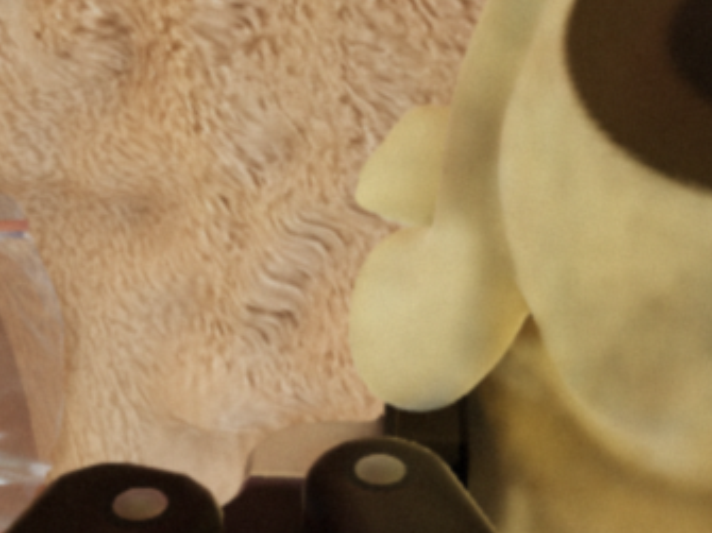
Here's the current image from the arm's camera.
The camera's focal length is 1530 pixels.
Q: Please verify whether the lens is less than 7 cm from the point at [400, 525].
a. No
b. Yes
A: a
Q: Give me the range from the camera to the point at [319, 122].
a. 48.3 cm
b. 24.5 cm
A: b
Q: depth of the point at [636, 521]
a. 30.5 cm
b. 66.9 cm
c. 146.7 cm
d. 13.9 cm
A: d
Q: How distant is the point at [226, 134] from the point at [636, 521]?
a. 12.7 cm
b. 1.3 cm
c. 2.8 cm
d. 6.0 cm
A: a
Q: in the picture how much farther away the point at [194, 132] is than the point at [674, 480]
a. 6.8 cm
b. 11.2 cm
c. 30.9 cm
d. 18.6 cm
A: b
Q: What distance separates the point at [674, 514] from the camera?
a. 13.8 cm
b. 6.9 cm
A: a
